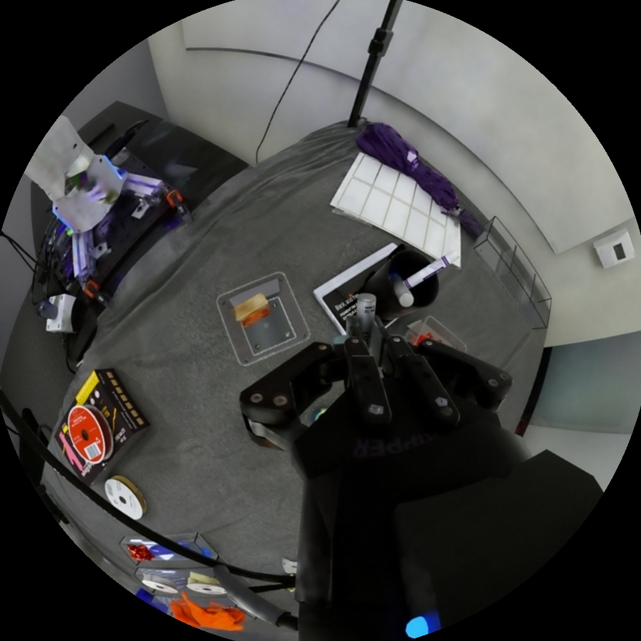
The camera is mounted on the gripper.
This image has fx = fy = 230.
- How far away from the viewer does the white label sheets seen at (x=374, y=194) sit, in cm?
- The camera is 44.1 cm from the white label sheets seen at (x=374, y=194).
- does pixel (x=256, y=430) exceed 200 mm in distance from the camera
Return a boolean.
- false
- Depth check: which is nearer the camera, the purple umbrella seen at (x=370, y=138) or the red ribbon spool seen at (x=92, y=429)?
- The red ribbon spool is closer to the camera.
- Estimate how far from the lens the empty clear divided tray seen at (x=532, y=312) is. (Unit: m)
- Estimated at 0.435 m.
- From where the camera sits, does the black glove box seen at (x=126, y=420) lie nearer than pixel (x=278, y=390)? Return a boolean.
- false
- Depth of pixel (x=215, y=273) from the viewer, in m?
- I'd estimate 0.361 m.
